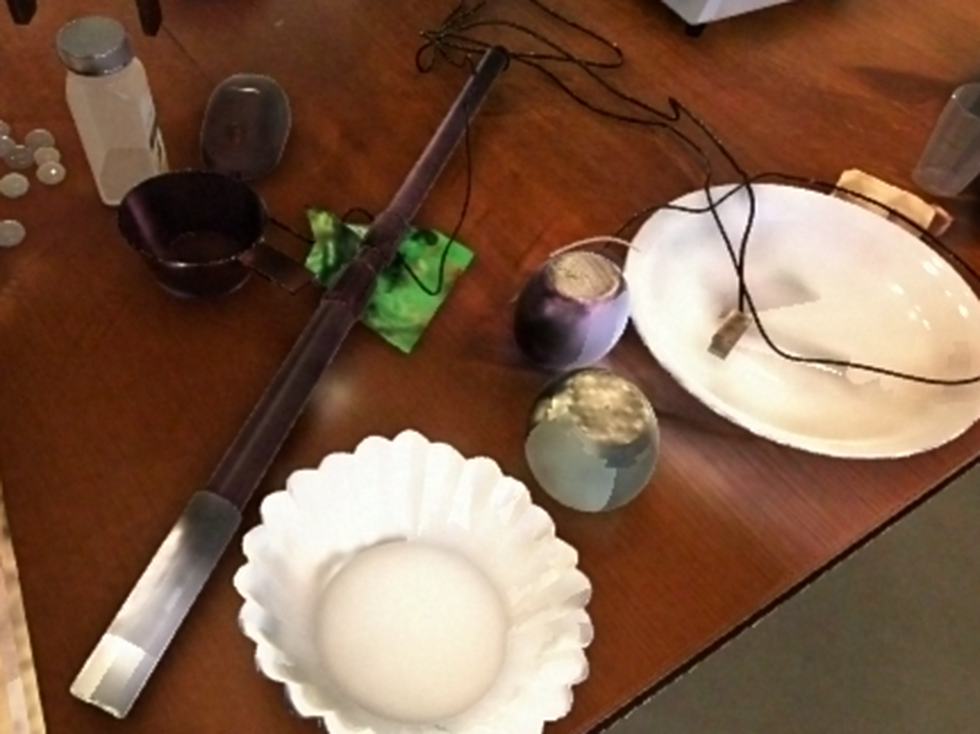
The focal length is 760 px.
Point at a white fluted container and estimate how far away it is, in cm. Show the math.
Position in the image: (374, 616)
Edge pixels: (286, 705), (543, 509)
Size in pixels = sqrt((543 - 286)^2 + (705 - 509)^2) = 323 px
Physical size ≈ 15.3 cm
Depth = focal length * physical size / size in pixels = 760 * 15.3 / 323 = 36.0 cm
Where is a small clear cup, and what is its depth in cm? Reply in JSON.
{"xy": [951, 144], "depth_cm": 53.7}
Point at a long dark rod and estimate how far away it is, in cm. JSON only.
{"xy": [267, 430], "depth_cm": 40.5}
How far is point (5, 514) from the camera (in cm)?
39.8
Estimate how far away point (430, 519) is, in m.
0.39
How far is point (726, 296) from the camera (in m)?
0.50
